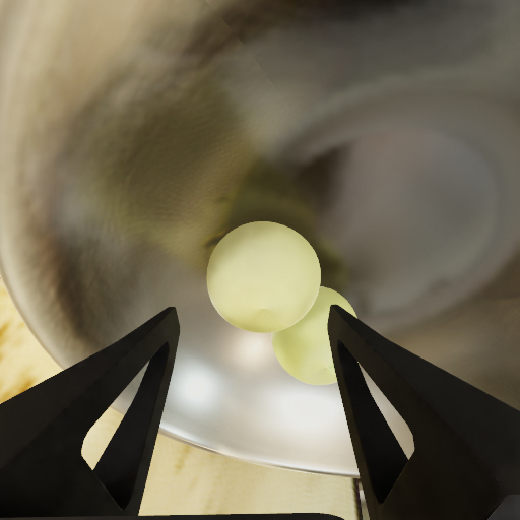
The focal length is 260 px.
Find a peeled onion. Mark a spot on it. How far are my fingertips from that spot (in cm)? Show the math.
Where the fingertips would meet: at (253, 316), depth ≈ 11.6 cm
Peeled onion: at (268, 279), depth ≈ 10.9 cm
Forward = object depth - fingertip depth = 10.9 - 11.6 = -0.7 cm
Right of the fingertips ≈ 0.6 cm
Down from the fingertips ≈ -1.7 cm
Distance = sqrt(forward^2 + right^2 + down^2) = sqrt((-0.7)^2 + 0.6^2 + (-1.7)^2) = 1.9 cm
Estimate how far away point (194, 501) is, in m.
0.155
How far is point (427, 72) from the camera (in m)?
0.092
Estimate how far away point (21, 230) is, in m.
0.061
